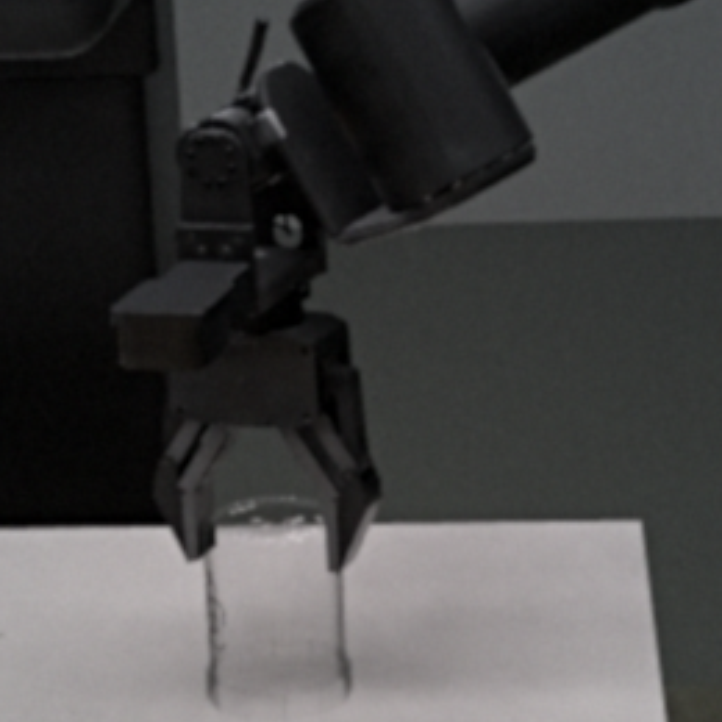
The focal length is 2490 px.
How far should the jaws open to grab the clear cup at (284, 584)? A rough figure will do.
7cm
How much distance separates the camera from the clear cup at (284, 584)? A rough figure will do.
125cm
